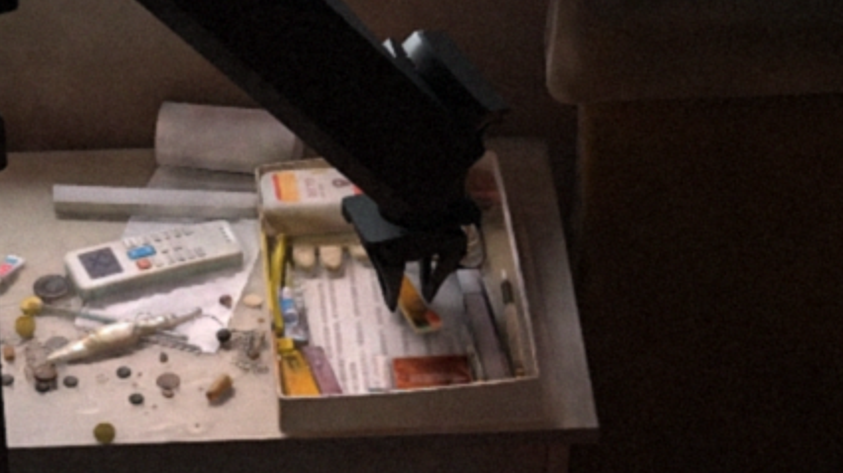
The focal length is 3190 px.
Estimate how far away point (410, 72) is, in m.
2.203
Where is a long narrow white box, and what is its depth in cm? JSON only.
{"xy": [163, 206], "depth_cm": 278.2}
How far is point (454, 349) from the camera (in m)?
2.657
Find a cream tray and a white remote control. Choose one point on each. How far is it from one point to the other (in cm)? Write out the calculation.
Cream tray: at (477, 398), depth ≈ 257.2 cm
White remote control: at (137, 252), depth ≈ 272.2 cm
Difference in the image plane ≈ 31.1 cm
Depth difference = 272.2 - 257.2 = 15.0 cm
Total distance = √(difference in the image plane² + depth difference²) = √(31.1² + 15.0²) = 34.5 cm
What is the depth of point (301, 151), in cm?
284.5
